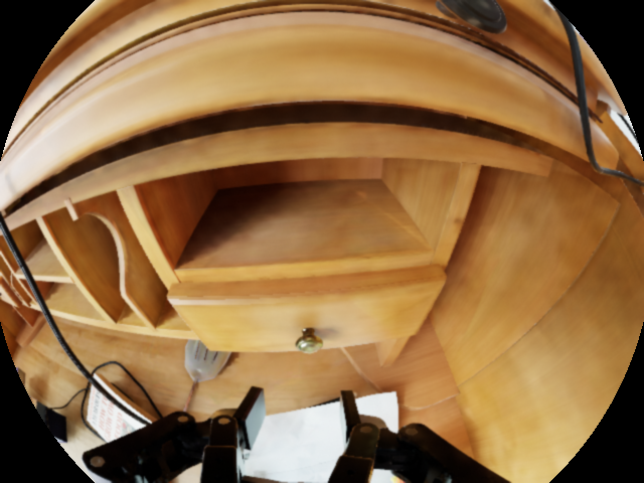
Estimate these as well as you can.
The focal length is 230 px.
(1) Where along the depth axis is the spatula seen at (197, 368), counting from the camera?
Solution: Approximately 11.5 inches
(2) Where along the depth axis is the spot at pixel (265, 298), counting from the camera?
Solution: Approximately 5.7 inches
(3) Where along the depth axis is the spot at pixel (322, 366), counting from the camera?
Solution: Approximately 12.6 inches
(4) Where along the depth axis is the spot at pixel (214, 181), counting from the camera?
Solution: Approximately 9.3 inches
